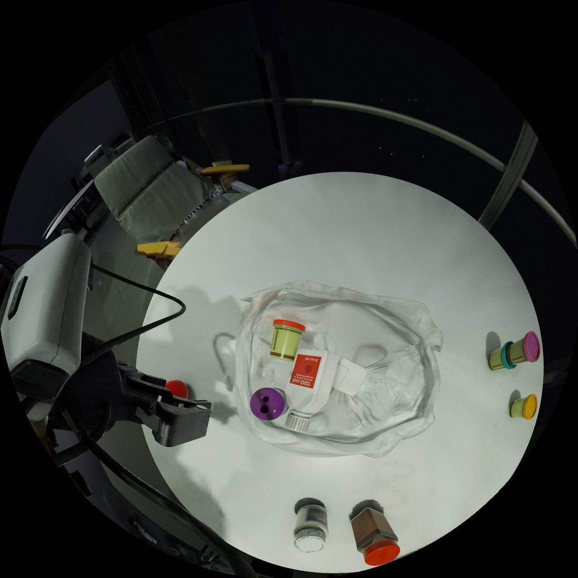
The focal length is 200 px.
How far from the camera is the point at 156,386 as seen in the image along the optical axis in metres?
0.131

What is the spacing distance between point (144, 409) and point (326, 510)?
0.992ft

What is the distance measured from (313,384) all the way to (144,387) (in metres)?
0.187

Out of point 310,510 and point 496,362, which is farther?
point 496,362

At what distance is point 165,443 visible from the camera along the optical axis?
85 mm

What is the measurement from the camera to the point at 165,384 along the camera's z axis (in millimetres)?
203

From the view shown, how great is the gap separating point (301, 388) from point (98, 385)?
0.732 feet

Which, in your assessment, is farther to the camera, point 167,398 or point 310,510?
point 310,510

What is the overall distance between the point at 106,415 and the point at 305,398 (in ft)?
0.702

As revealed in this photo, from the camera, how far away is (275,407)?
21.5cm

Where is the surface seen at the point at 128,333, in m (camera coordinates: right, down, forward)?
(-0.118, 0.033, 0.112)

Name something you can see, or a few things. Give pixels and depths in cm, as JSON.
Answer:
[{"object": "small white block", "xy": [351, 376], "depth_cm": 24.9}, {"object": "small container", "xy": [319, 513], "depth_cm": 15.2}, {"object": "white bottle", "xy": [306, 396], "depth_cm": 22.5}, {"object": "yellow tub", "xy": [282, 335], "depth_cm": 27.7}]

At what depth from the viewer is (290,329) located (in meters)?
0.279

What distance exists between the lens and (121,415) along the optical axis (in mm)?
82

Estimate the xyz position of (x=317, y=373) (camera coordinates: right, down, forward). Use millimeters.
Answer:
(36, 105, 234)

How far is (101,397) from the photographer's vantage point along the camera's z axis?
6.9 centimetres

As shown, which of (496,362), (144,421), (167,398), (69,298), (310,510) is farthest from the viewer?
(496,362)

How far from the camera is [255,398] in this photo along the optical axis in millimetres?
224
